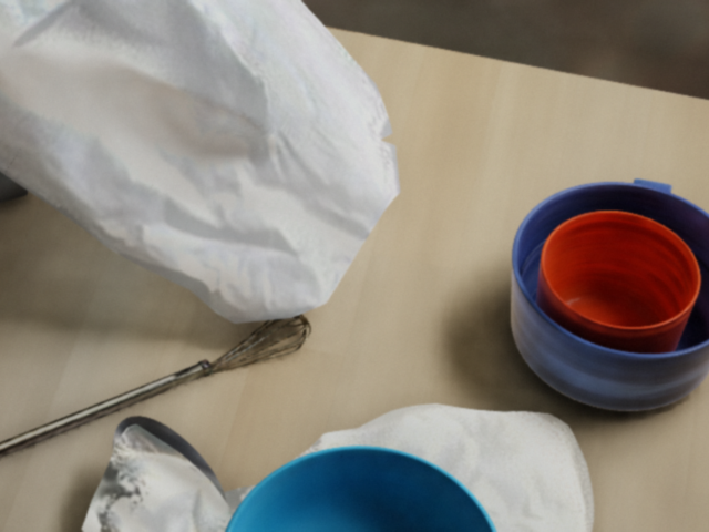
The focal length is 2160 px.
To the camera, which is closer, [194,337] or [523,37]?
[194,337]

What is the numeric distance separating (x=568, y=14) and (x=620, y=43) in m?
0.04

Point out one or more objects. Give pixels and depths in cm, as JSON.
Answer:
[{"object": "metal whisk", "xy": [126, 398], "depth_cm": 96.8}]

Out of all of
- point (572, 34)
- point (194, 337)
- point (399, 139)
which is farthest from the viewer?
point (572, 34)

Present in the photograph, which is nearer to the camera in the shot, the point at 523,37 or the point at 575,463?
the point at 575,463

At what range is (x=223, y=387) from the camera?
983 millimetres

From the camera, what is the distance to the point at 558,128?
44.06 inches

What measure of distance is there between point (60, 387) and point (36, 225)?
0.334 feet

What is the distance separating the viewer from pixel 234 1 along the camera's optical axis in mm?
999

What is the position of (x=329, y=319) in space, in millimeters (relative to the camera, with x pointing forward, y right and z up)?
(1017, -12, -25)

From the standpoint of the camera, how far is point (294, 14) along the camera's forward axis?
1032mm

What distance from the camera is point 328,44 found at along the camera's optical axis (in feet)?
3.42

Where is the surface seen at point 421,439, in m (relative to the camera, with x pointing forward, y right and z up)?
(0.955, 0.030, -0.077)

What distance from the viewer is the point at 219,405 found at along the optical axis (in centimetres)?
97.6

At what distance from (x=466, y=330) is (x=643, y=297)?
8.6 centimetres

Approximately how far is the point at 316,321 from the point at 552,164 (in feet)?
0.54

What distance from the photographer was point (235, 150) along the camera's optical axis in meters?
0.98

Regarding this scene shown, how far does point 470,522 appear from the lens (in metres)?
0.89
